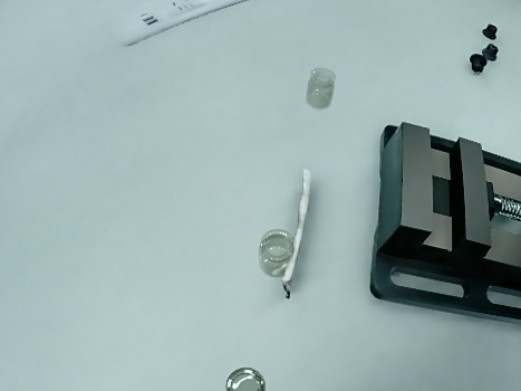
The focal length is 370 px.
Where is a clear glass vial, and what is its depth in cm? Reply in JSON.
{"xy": [283, 247], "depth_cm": 23.1}
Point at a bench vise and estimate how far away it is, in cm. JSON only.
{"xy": [414, 223], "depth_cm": 19.1}
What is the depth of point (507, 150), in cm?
26.8
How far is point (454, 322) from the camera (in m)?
0.215
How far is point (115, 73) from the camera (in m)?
0.303
